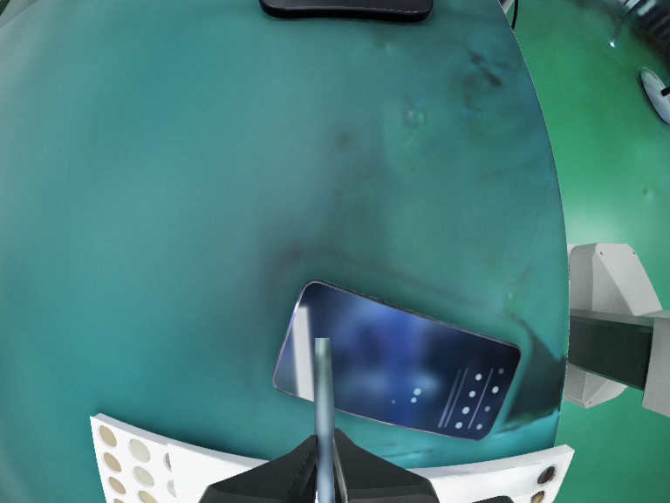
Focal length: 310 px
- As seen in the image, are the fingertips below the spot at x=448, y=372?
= yes
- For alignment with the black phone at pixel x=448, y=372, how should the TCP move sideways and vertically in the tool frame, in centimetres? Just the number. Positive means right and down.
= (7.9, -0.7)
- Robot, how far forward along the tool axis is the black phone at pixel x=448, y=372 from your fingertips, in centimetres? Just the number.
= 6.3
